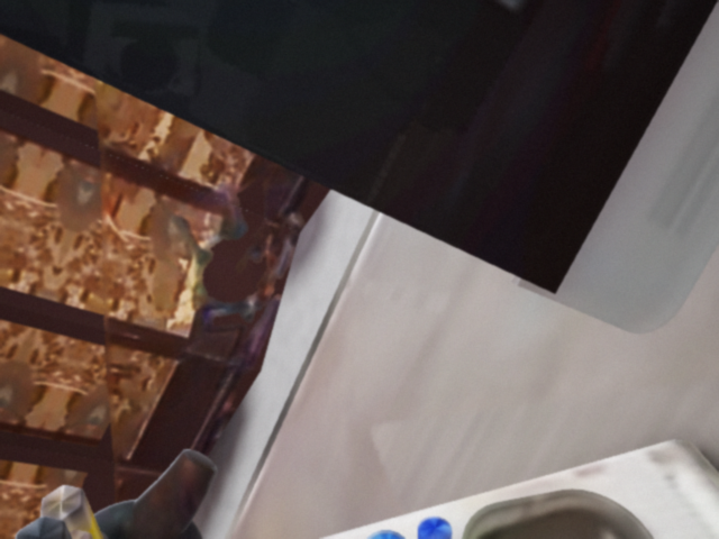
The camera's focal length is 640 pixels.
Which is at less depth: point x=717, y=9 or point x=420, y=247?
point x=717, y=9
Distance of point x=543, y=531 from the lens?
199 millimeters
How far is point x=153, y=72 from me, looking through this camera?
109 millimeters
